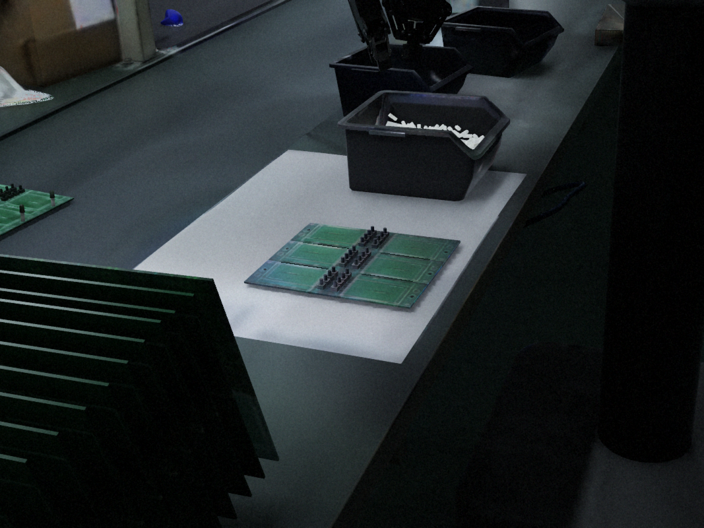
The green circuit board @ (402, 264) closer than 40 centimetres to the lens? nope
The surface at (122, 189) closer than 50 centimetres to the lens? nope
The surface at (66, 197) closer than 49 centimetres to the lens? nope
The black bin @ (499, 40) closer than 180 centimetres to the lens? yep
